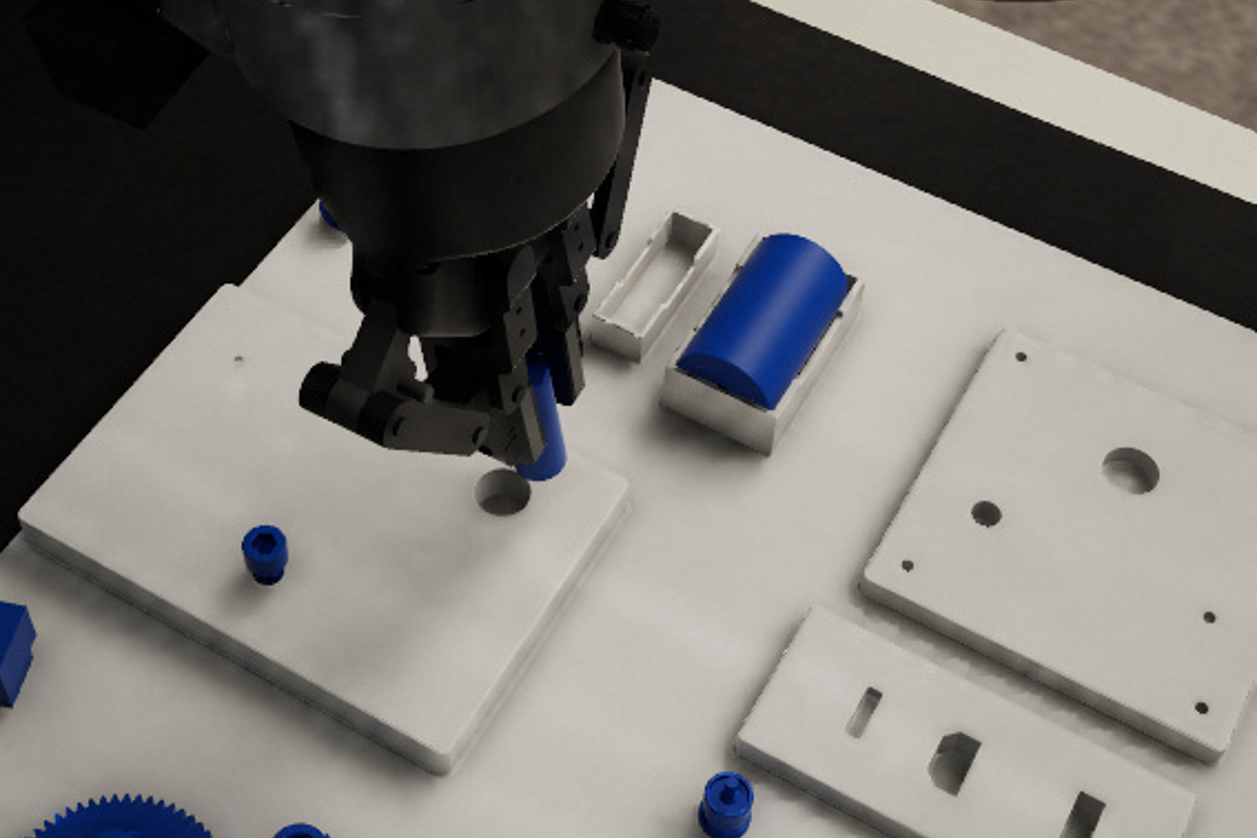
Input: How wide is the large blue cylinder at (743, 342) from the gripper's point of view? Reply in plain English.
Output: It measures about 1.3 inches.
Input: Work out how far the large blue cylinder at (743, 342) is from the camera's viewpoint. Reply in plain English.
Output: Somewhere near 23.7 inches.
